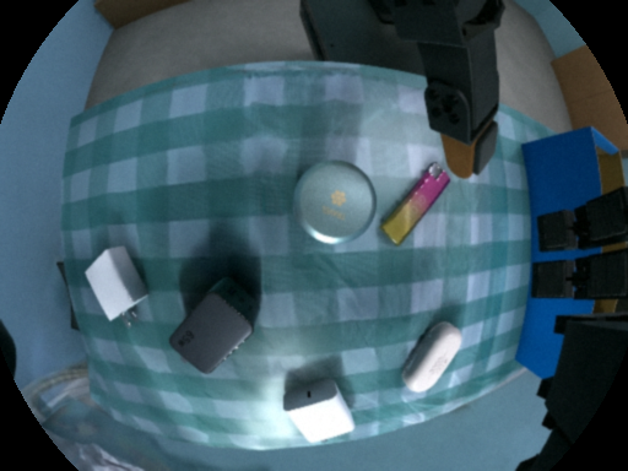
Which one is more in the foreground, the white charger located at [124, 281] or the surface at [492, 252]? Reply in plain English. It looks like the white charger located at [124, 281] is nearer.
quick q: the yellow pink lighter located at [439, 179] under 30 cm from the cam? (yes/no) Yes
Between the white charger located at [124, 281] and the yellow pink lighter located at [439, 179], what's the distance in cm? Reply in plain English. I get 28.0 cm.
